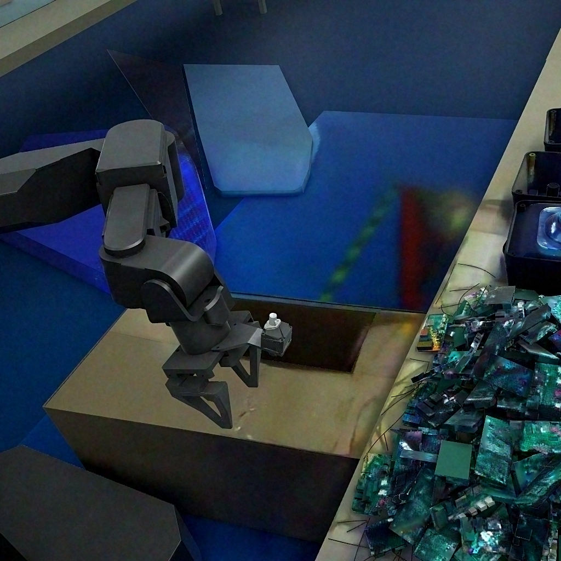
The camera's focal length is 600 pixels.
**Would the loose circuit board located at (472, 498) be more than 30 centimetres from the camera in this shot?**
Yes.

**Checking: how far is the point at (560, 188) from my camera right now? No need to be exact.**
Somewhere near 108 centimetres.

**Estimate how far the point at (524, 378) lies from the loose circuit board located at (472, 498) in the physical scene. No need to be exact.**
14 centimetres or so.

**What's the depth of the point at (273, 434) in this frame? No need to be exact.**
The point at (273, 434) sits about 121 centimetres away.

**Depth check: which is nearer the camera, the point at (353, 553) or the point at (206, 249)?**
The closer one is the point at (353, 553).

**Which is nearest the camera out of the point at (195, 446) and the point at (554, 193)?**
The point at (554, 193) sits closer.

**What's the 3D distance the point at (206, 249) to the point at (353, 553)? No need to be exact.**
roughly 172 centimetres

